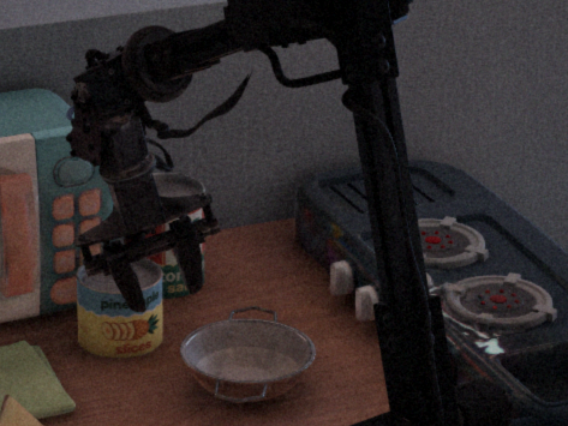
Please tell me the depth of the round metal container at column 225, row 367 as seen from the camera. (in meters) 1.64
How far back from the spot at pixel column 21, row 143 is the spot at pixel column 561, row 209 along the optical axis? (in meters) 0.37
From the camera, how far is the spot at pixel column 159, row 113? (in meters) 1.82
What is the depth value of the spot at pixel column 53, row 245? (in meters) 1.70
Checking: how far is the spot at pixel column 308, row 90 from my camera right now? (in meters) 1.86
